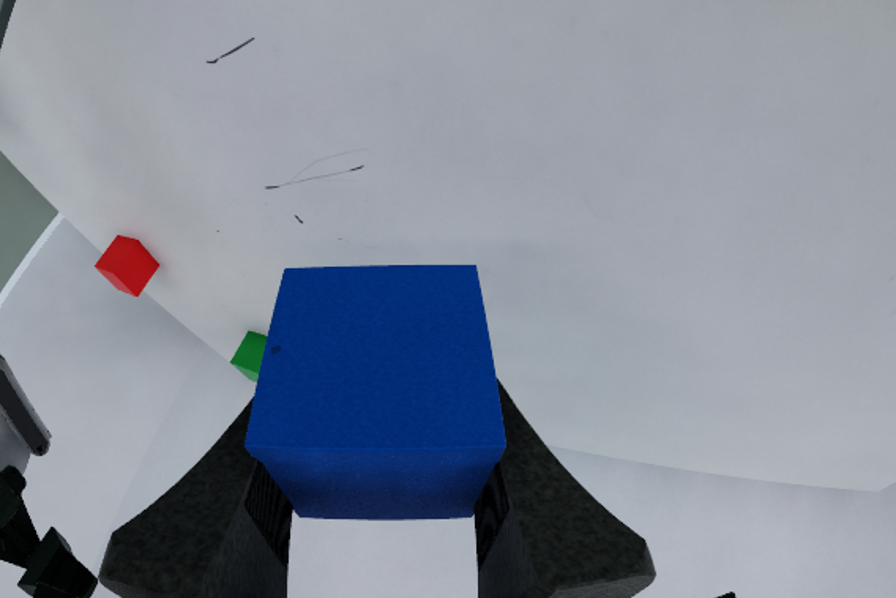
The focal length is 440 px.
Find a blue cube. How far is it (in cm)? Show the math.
Position in the image: (371, 368)
Edge pixels: (253, 392), (498, 392)
Size in pixels = 498 − 253 = 245 px
Physical size ≈ 4.9 cm
Depth = focal length × physical size / size in pixels = 440 × 4.9 / 245 = 8.8 cm
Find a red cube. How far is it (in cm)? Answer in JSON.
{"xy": [133, 265], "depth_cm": 43.4}
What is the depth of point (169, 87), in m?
0.20
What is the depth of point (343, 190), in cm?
23.4
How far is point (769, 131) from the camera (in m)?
0.10
